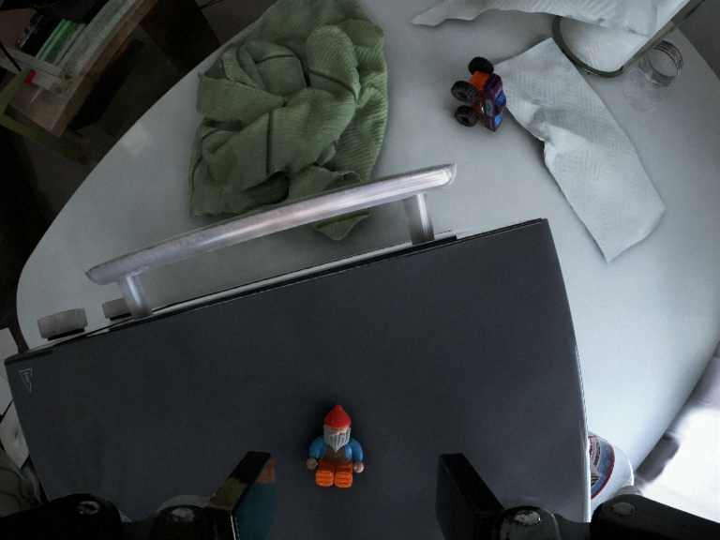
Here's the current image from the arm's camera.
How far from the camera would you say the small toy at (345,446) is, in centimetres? 14.6 cm
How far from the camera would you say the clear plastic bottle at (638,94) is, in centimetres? 34.9 cm
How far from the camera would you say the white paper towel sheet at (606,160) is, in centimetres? 36.4 cm
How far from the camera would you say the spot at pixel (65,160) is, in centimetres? 115.3 cm
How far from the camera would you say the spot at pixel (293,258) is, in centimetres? 36.3 cm
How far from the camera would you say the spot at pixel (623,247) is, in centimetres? 35.7 cm
